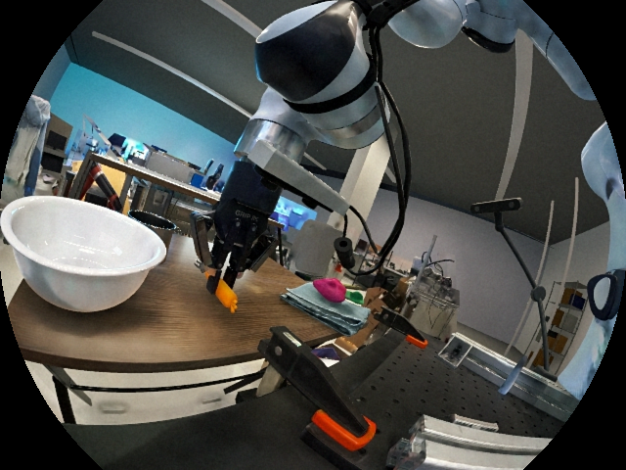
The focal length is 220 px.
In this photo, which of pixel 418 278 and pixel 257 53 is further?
pixel 418 278

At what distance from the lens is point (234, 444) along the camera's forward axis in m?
0.07

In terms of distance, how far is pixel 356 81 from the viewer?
5.98 inches

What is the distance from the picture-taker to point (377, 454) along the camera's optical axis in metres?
0.08

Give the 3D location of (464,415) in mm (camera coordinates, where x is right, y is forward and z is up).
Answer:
(150, 123, -179)

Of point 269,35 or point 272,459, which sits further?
point 269,35

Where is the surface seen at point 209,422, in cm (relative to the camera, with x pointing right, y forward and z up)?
(-5.9, 8.2, -10.8)

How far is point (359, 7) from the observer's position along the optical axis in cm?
11.1

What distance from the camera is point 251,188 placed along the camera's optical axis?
0.24 m

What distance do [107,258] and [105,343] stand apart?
0.15 metres

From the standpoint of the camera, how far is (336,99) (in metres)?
0.16

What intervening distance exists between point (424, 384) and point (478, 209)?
536 millimetres

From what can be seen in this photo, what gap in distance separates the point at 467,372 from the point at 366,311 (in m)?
0.27

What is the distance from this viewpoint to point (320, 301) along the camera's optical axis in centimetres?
44.7

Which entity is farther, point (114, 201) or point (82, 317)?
point (114, 201)

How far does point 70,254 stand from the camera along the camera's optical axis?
0.15m

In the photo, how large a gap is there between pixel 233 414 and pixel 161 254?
0.556 ft
